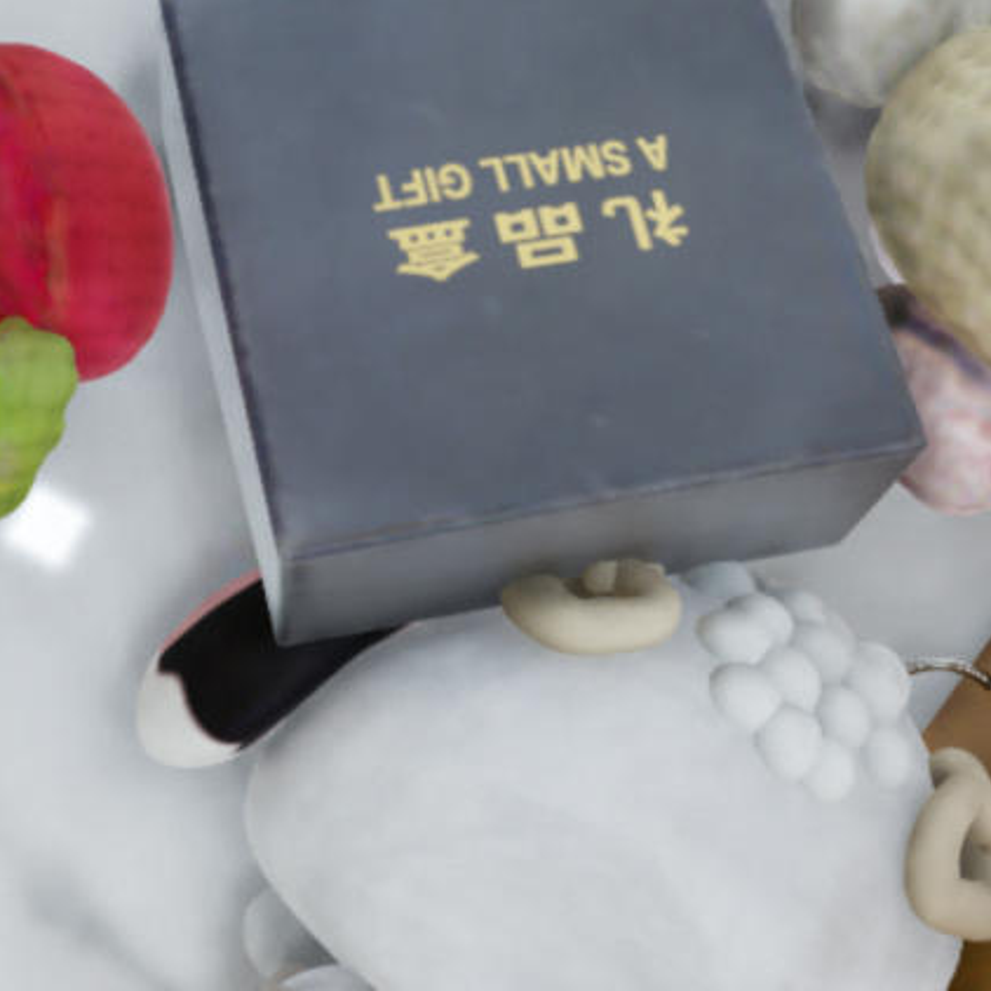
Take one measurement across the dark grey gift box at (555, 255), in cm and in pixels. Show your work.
Real size ~ 7.4 cm
Endpoints: (202, 320), (842, 203)
Apparent size = sqrt((842 - 202)**2 + (320 - 203)**2) = 651 px
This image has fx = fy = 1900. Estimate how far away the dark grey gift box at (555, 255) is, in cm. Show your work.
Distance = focal length * real size / apparent size = 1900 * 7.4 / 651 = 21.6 cm
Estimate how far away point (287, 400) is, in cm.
20.0
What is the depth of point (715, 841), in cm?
20.8
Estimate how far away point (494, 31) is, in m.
0.222
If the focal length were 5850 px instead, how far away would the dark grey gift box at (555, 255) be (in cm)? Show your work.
Distance = focal length * real size / apparent size = 5850 * 7.4 / 651 = 66.5 cm
